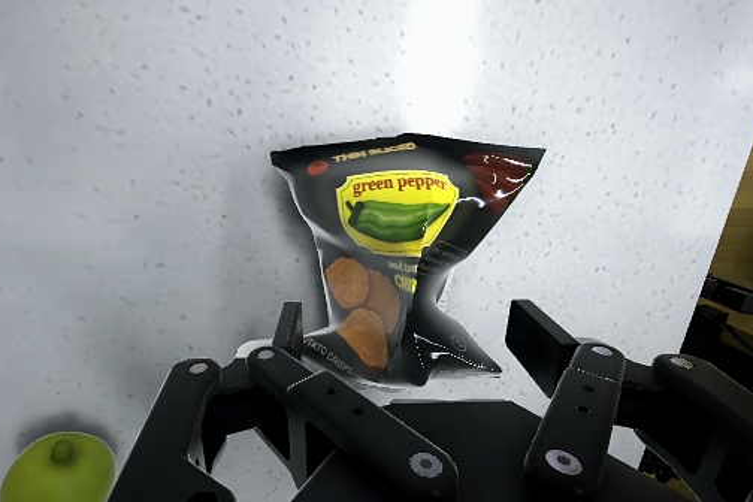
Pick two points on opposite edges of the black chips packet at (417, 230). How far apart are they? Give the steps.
Physical size: about 12.3 cm
Endpoints: (405, 133), (436, 379)
Size in the image = sqrt((436 - 405)^2 + (379 - 133)^2) = 248 px
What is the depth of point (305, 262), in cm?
23.1
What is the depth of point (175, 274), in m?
0.228
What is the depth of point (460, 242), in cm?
18.3
